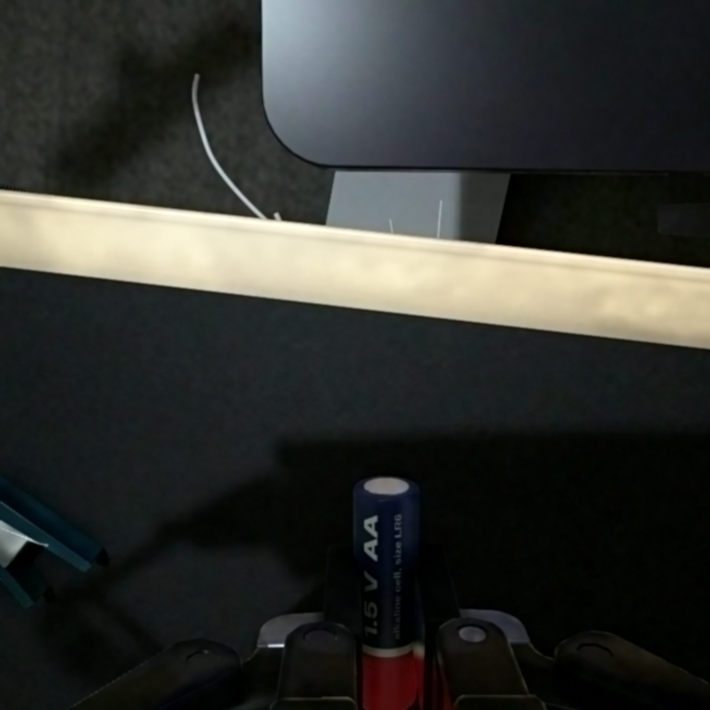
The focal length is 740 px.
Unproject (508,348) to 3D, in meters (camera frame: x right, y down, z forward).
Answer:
(0.041, -0.002, 0.197)

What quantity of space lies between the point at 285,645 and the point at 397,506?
0.131 ft

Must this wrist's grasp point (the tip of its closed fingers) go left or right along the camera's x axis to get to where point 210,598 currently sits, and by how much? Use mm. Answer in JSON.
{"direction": "left", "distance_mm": 48}

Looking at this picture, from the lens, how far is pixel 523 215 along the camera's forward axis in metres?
0.928

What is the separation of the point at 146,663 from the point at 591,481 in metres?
0.131

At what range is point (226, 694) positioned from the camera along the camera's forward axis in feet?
0.371

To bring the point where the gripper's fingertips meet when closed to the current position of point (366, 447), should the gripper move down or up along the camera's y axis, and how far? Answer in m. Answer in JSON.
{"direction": "up", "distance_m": 0.026}

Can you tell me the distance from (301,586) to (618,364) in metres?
0.107

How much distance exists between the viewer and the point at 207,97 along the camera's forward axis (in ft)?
2.995

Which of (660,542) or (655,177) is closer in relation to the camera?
(660,542)

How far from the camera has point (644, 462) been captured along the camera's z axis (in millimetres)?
201

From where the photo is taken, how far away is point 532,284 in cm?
19.8

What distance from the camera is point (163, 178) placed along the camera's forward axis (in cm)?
93.2

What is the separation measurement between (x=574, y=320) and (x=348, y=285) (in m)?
0.062

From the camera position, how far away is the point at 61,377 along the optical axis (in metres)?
0.201

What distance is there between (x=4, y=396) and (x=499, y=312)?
137 millimetres

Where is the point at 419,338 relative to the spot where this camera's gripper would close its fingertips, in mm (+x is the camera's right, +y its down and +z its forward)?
(10, -56, 28)

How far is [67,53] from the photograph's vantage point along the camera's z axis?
908 mm

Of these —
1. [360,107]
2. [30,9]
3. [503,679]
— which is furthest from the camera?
[30,9]

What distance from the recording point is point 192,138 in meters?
0.922

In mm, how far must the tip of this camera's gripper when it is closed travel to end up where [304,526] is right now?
44

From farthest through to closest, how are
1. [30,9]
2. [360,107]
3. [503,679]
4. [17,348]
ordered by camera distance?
[30,9] → [360,107] → [17,348] → [503,679]

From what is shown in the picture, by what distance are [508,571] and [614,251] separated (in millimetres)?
803

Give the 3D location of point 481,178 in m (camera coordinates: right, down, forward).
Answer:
(0.158, -0.220, 0.921)

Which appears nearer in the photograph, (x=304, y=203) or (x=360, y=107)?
(x=360, y=107)

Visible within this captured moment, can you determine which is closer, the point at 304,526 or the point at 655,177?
the point at 304,526

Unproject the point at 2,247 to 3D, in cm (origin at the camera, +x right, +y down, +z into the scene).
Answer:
(-9.5, -2.9, 19.9)
